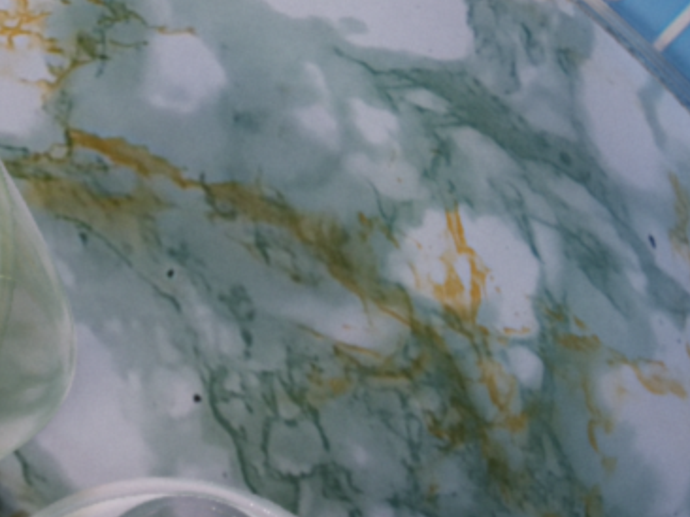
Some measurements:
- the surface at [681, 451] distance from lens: 20 centimeters
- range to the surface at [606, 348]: 20 centimeters
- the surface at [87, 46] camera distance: 20 centimeters
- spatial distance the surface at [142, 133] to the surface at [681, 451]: 21 centimeters
